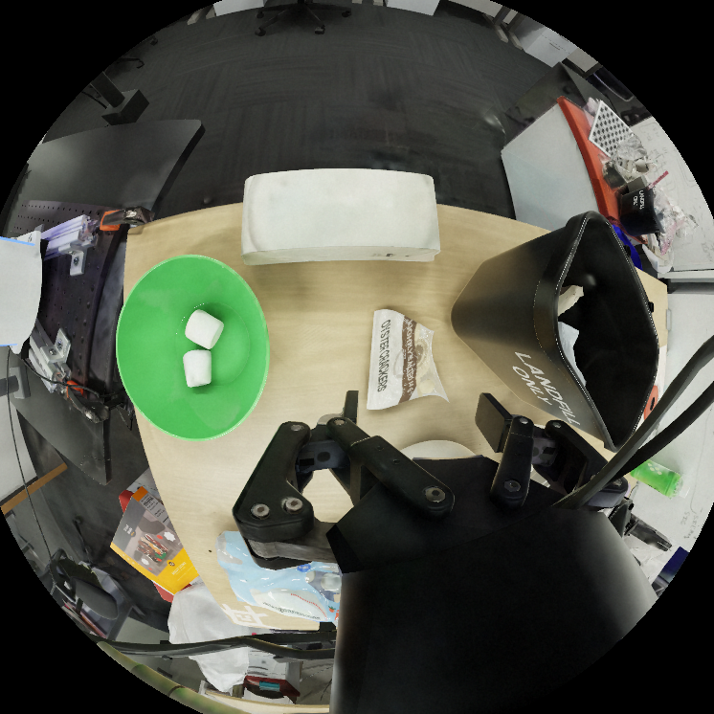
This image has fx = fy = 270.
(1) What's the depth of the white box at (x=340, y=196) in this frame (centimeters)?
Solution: 19.1 cm
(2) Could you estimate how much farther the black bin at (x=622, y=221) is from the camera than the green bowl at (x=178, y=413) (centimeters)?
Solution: 26.5 cm
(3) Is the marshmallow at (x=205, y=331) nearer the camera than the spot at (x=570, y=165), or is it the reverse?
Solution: the marshmallow at (x=205, y=331)
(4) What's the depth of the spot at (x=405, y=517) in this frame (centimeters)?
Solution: 6.4 cm
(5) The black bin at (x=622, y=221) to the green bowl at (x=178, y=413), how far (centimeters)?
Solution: 120.1 cm
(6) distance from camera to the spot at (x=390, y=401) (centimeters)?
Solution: 26.1 cm
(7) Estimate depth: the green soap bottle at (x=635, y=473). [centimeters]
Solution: 37.7 cm
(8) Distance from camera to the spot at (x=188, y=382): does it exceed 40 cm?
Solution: no
